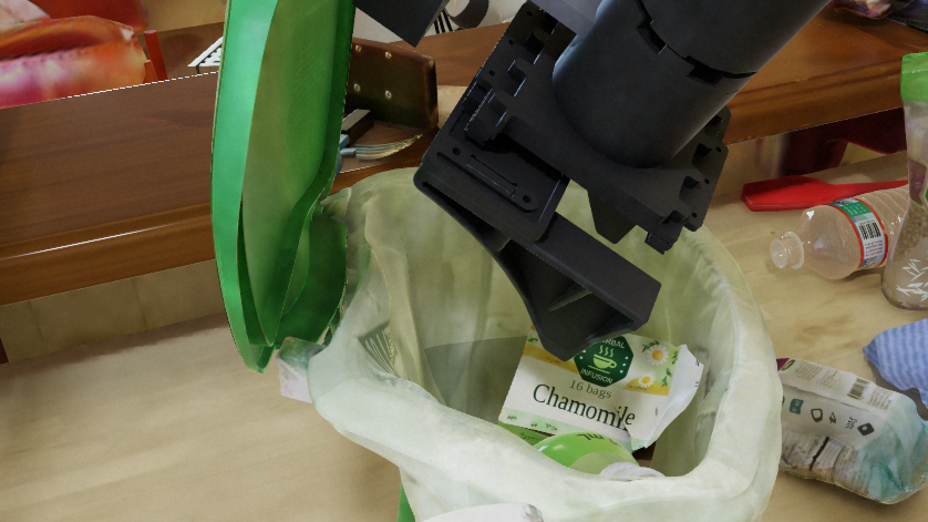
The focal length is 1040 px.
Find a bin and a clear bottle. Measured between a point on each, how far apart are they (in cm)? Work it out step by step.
Bin: at (296, 292), depth: about 46.7 cm
Clear bottle: at (856, 219), depth: about 85.8 cm
Difference in the image plane: about 38.1 cm
Depth difference = 85.8 - 46.7 = 39.1 cm
Distance = sqrt(difference in the image plane^2 + depth difference^2) = sqrt(38.1^2 + 39.1^2) = 54.6 cm
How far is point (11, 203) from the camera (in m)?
0.730
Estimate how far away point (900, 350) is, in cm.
76.4
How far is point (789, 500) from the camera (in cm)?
67.1
